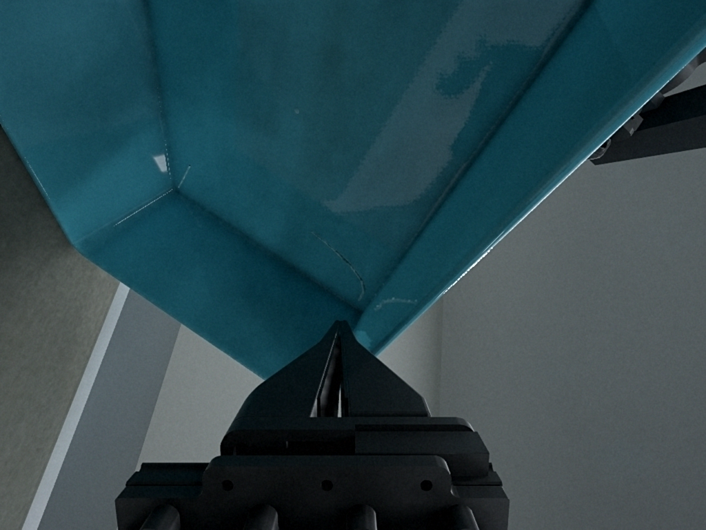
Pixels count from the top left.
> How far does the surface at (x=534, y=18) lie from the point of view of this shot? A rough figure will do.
Roughly 5 inches
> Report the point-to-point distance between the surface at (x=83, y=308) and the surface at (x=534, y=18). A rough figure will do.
Roughly 15 inches
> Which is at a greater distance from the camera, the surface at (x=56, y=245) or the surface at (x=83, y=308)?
The surface at (x=83, y=308)
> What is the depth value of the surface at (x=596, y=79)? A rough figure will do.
Roughly 3 inches
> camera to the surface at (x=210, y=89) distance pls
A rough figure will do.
Roughly 9 inches
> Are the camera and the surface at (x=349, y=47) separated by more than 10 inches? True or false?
False
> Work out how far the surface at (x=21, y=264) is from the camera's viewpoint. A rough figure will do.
Roughly 9 inches
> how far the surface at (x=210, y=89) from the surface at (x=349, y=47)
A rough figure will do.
Roughly 4 inches
